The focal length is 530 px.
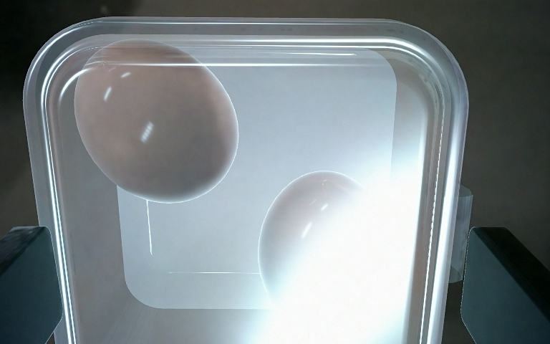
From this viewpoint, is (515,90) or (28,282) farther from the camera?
(515,90)

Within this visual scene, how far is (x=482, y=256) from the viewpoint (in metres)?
0.103

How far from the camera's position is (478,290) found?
105mm

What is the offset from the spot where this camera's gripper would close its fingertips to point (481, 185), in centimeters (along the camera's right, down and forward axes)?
(7.4, -1.3, 6.0)

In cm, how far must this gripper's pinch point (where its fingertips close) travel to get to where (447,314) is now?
10.7

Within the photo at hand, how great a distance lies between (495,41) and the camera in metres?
0.169

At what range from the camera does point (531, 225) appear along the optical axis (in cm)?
18.8

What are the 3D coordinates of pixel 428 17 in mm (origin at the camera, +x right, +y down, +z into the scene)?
(48, -48, 167)

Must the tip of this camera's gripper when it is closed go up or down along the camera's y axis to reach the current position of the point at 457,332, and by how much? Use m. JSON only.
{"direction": "down", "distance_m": 0.043}

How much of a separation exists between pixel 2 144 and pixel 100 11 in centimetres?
5.7

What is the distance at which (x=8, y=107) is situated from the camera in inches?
6.91

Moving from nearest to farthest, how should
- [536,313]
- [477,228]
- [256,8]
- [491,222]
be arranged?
[536,313], [477,228], [256,8], [491,222]

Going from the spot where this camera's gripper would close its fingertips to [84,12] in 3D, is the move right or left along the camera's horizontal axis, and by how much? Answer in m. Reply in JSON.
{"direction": "left", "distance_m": 0.057}

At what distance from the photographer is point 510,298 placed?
9.0 cm

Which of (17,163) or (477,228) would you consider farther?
(17,163)

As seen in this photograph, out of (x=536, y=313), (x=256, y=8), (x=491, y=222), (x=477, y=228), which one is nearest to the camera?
(x=536, y=313)

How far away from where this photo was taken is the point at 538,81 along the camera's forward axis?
0.173m

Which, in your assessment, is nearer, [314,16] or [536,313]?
[536,313]

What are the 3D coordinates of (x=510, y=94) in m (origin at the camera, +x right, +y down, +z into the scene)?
(0.077, -0.025, 0.174)

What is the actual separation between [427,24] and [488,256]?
92 mm

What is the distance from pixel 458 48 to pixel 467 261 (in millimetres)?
84

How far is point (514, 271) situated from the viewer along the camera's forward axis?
90 millimetres

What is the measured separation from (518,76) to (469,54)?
0.060 feet

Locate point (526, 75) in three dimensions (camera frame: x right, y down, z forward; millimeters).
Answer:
(81, -31, 173)

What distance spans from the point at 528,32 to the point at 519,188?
52 millimetres

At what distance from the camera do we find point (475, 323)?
107 mm
